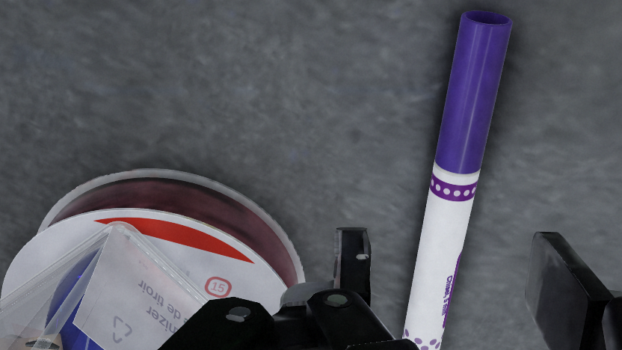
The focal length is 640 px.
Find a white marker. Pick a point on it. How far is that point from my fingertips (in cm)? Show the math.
Where the fingertips would meet: at (446, 263), depth ≈ 17.4 cm
White marker: at (447, 213), depth ≈ 20.2 cm
Forward = object depth - fingertip depth = 20.2 - 17.4 = 2.8 cm
Right of the fingertips ≈ 0.5 cm
Down from the fingertips ≈ -1.4 cm
Straight-line distance = sqrt(forward^2 + right^2 + down^2) = sqrt(2.8^2 + 0.5^2 + (-1.4)^2) = 3.2 cm
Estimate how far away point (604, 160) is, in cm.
20.7
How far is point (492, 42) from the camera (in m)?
0.172
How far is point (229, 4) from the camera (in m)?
0.181
